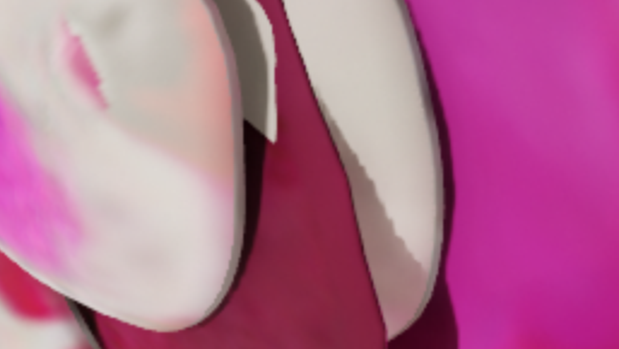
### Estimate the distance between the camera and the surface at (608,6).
About 10.0 centimeters.

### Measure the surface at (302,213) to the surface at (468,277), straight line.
About 2.0 centimeters, straight-line.

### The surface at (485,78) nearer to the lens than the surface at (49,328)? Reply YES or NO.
YES

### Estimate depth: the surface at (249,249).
Around 14.0 centimeters.

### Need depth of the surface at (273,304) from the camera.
Maybe 14.2 centimeters.

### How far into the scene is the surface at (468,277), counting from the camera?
The camera is 13.2 centimeters from the surface at (468,277).

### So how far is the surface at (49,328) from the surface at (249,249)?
Roughly 5.5 centimeters.

